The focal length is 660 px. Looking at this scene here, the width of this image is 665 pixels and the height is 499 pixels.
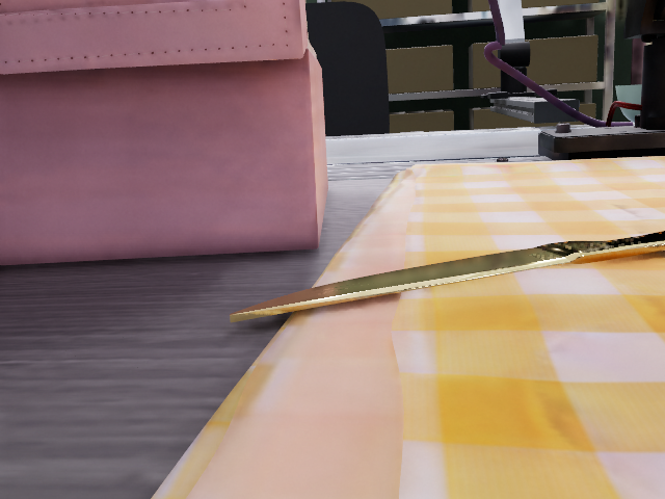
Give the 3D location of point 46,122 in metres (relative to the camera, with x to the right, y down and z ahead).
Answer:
(-0.109, -0.049, 0.254)

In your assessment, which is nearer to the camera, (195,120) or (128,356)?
(128,356)

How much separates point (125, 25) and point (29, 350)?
109 mm

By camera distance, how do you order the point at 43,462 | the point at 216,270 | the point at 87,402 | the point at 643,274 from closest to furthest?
the point at 43,462, the point at 87,402, the point at 643,274, the point at 216,270

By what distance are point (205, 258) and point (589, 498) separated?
194 mm

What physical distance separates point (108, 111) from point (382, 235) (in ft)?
0.383

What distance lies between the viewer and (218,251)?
26.5 centimetres

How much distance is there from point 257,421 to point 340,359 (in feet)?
0.104

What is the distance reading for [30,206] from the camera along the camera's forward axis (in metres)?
0.262

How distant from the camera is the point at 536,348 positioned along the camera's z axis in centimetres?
14.5

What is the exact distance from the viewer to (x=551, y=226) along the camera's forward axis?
0.269m

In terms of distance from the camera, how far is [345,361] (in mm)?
146

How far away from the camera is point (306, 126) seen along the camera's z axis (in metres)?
0.253

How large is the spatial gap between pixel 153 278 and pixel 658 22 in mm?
394

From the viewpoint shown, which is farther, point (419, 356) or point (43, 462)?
point (419, 356)

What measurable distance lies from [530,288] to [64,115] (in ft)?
0.597

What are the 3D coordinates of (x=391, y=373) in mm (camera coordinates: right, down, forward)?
(12, 26, 138)

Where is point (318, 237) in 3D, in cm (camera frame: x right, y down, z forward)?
(-0.6, -0.5, 26.5)

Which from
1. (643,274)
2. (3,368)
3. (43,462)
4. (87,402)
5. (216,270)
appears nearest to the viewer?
(43,462)

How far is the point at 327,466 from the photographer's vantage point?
0.105 m

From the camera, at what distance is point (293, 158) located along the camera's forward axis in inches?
10.07

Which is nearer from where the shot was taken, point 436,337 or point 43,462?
point 43,462

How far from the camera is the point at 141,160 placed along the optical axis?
25.7 centimetres
